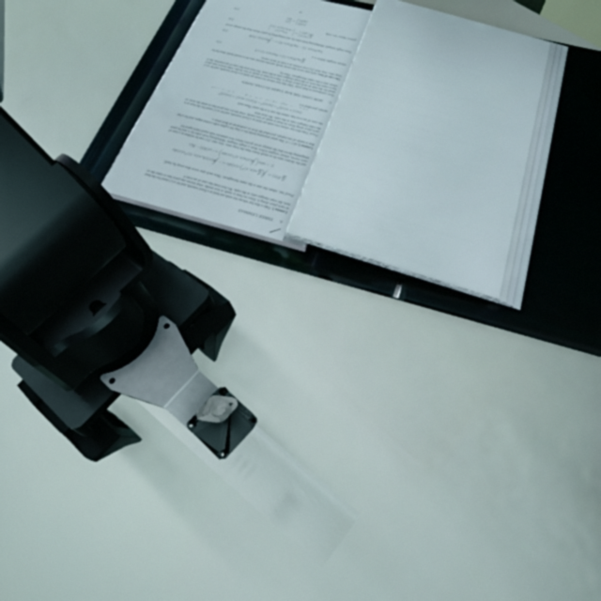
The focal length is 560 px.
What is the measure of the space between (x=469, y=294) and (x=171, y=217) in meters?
0.260

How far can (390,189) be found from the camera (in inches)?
18.52

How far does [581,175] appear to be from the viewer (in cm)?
49.8

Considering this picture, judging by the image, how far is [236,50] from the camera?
55.7 cm

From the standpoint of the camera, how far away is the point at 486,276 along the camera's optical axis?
17.42 inches

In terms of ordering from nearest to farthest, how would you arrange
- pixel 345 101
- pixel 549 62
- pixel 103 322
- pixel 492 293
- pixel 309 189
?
1. pixel 103 322
2. pixel 492 293
3. pixel 309 189
4. pixel 345 101
5. pixel 549 62

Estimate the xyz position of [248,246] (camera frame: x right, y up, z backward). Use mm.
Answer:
(-44, 46, -473)

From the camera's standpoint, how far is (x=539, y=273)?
0.458 metres

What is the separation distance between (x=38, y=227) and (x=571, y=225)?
42.3 centimetres

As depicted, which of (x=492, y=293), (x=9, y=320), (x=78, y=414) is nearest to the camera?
(x=9, y=320)

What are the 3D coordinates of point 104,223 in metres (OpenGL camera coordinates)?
(-0.083, 0.033, -0.236)

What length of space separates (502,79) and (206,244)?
1.046ft

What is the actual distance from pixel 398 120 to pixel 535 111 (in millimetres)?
129

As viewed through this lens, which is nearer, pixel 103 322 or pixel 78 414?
pixel 103 322

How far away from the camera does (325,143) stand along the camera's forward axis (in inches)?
19.14

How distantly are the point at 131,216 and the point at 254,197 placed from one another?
10.8cm

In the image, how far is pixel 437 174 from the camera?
1.571ft

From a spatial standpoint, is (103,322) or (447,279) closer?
(103,322)

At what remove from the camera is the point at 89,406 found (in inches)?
11.43

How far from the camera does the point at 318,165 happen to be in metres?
0.476

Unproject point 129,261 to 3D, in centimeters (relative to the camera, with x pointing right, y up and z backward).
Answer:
(-8.3, 1.9, -27.1)

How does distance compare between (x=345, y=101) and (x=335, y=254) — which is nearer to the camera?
(x=335, y=254)

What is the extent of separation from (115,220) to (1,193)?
48mm
